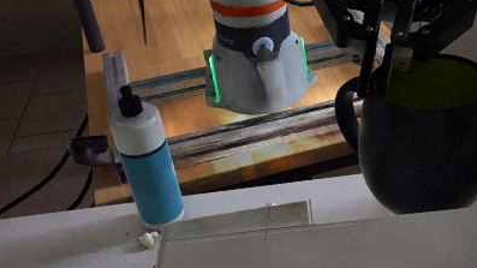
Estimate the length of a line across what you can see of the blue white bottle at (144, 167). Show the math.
Physical size ≈ 6.1 cm
Opposite edges: (125, 173), (171, 159)
Size in the image = √((171 - 125)² + (173 - 159)²) = 48 px
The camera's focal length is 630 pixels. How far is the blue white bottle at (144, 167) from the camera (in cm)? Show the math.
Depth = focal length × physical size / size in the image = 630 × 6.1 / 48 = 80.1 cm
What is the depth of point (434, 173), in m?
0.435
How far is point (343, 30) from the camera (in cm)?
46.4
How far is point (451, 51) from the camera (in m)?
2.082
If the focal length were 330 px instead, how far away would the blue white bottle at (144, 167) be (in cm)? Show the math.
Depth = focal length × physical size / size in the image = 330 × 6.1 / 48 = 41.9 cm
